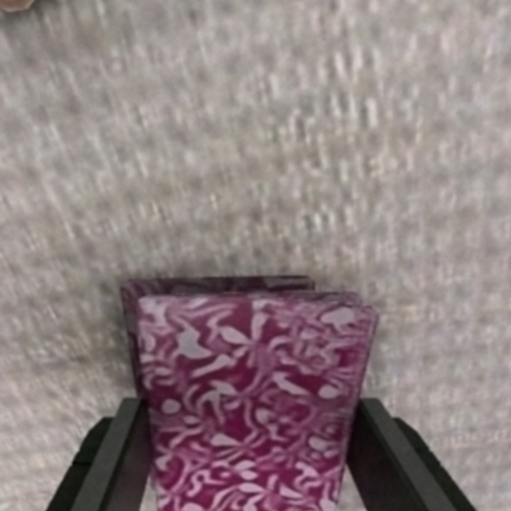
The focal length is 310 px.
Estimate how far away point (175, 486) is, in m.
0.098
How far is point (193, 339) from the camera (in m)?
0.082
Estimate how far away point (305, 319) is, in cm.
7.7
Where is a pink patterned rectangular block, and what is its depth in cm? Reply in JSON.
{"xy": [261, 395], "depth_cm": 8.8}
